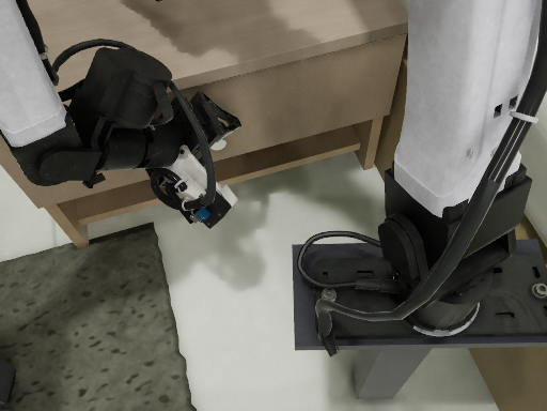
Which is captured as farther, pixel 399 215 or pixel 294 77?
pixel 294 77

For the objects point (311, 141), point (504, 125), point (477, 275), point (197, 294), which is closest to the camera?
point (504, 125)

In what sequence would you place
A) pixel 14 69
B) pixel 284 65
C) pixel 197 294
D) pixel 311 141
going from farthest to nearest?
pixel 311 141 → pixel 197 294 → pixel 284 65 → pixel 14 69

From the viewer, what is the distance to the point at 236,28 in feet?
2.113

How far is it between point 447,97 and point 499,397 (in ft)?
1.933

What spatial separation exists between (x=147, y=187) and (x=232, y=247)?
0.180m

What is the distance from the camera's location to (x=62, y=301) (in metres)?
0.818

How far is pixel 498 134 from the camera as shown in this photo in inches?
10.87

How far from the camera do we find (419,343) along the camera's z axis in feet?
1.384

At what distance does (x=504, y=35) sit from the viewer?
23.1cm

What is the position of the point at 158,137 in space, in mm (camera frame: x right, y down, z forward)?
(-126, -75, 563)

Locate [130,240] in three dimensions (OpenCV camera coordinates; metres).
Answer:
(-0.242, 0.059, 0.868)

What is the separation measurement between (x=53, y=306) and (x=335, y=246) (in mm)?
546

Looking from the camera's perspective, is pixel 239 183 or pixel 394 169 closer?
pixel 394 169

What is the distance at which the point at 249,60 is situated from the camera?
2.013ft

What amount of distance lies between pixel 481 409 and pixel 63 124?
0.655 metres

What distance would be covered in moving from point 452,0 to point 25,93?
33.3cm

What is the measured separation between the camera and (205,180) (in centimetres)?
59.5

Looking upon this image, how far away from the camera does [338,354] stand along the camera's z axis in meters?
0.771

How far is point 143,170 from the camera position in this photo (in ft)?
2.390

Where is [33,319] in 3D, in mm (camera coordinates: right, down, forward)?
(-378, 179, 806)

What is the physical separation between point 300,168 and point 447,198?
0.661 m
